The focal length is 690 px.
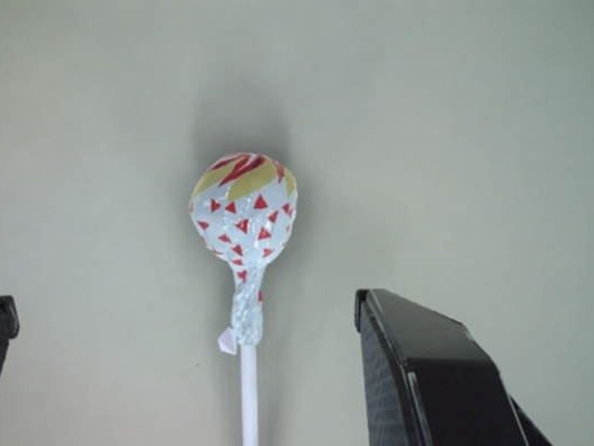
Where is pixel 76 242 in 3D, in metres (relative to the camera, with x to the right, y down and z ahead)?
(-0.056, 0.005, 0.175)

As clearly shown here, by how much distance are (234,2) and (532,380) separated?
0.122m

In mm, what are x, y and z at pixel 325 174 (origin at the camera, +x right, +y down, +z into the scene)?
(7, -12, 174)

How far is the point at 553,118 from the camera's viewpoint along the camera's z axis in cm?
17.4

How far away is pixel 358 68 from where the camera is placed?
0.572 feet

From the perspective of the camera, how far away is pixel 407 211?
0.571 feet

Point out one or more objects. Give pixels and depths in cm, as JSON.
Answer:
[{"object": "white lollipop", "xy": [255, 194], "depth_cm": 14.8}]

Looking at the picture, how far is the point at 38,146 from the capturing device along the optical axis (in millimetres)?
175

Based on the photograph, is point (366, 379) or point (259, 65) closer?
point (366, 379)

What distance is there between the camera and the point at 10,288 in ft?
0.575

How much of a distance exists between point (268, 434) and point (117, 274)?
0.056 meters

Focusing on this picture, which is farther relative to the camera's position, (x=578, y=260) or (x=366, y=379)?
(x=578, y=260)

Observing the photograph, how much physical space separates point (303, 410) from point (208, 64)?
0.299 ft

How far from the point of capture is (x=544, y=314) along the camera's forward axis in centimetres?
17.4

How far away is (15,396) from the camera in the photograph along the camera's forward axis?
175mm

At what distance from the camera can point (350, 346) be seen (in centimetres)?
17.4

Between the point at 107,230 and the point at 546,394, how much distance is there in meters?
0.119
